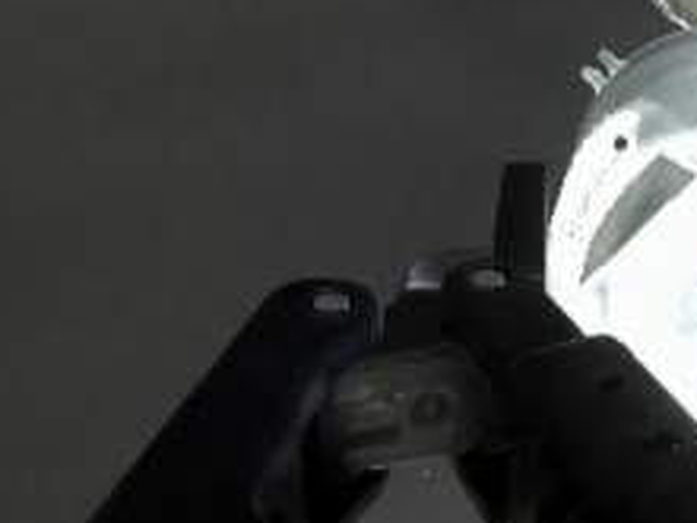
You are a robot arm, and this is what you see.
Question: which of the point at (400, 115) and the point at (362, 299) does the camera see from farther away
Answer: the point at (400, 115)

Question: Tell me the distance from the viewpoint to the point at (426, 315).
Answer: ~124 millimeters

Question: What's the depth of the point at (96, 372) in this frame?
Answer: ~513 millimeters

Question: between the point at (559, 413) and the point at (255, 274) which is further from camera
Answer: the point at (255, 274)

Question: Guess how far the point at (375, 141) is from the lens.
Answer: ~423 millimeters

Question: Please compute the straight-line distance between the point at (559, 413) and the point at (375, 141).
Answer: ~340 millimeters

